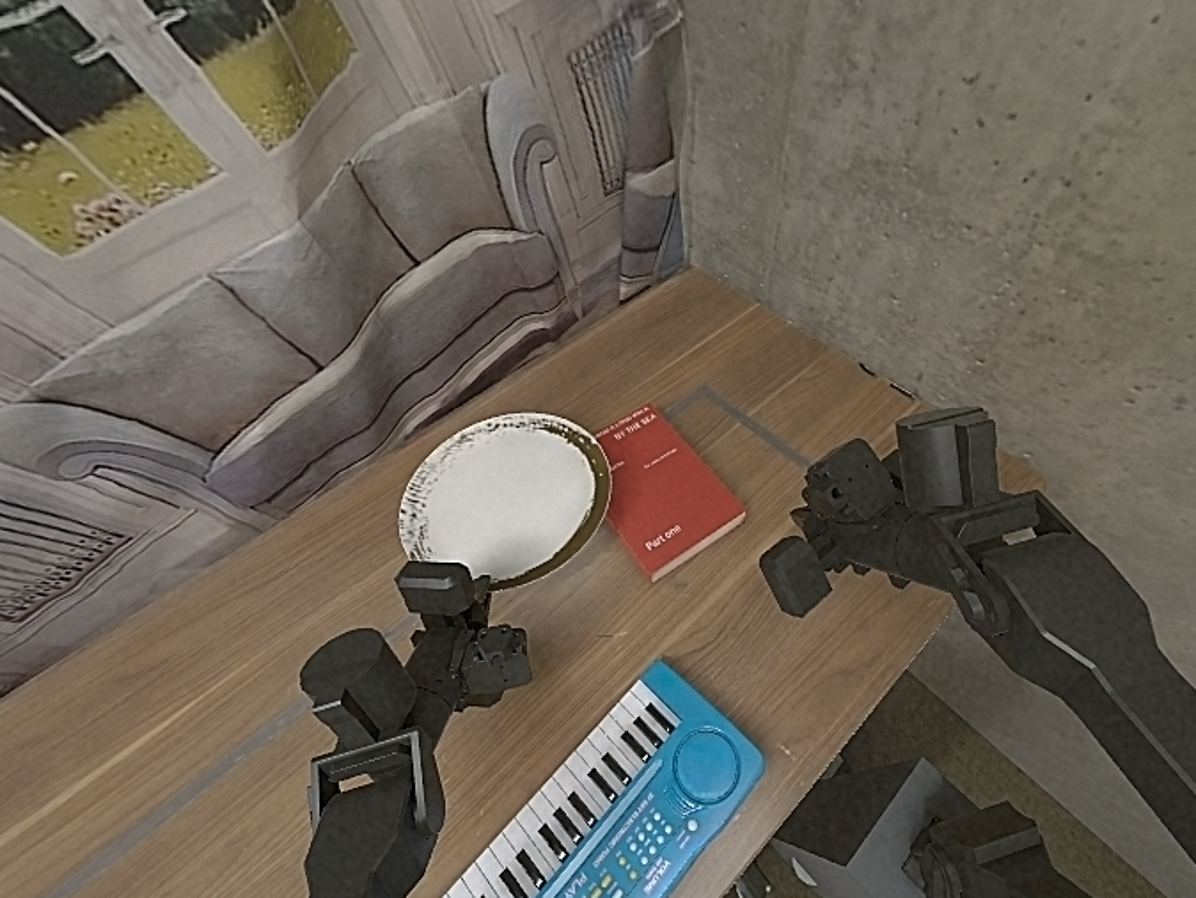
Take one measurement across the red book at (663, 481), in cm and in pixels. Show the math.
Physical size ≈ 16.2 cm
Opposite edges: (607, 522), (699, 456)
Size in pixels = sqrt((699 - 607)^2 + (522 - 456)^2) = 113 px
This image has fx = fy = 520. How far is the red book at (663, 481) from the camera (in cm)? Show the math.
Distance from the camera = focal length * physical size / size in pixels = 520 * 16.2 / 113 = 74.5 cm
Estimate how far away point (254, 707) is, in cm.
62.0
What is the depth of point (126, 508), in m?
0.610
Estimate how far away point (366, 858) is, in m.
0.325
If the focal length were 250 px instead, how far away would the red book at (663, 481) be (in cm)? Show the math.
Distance from the camera = focal length * physical size / size in pixels = 250 * 16.2 / 113 = 35.8 cm
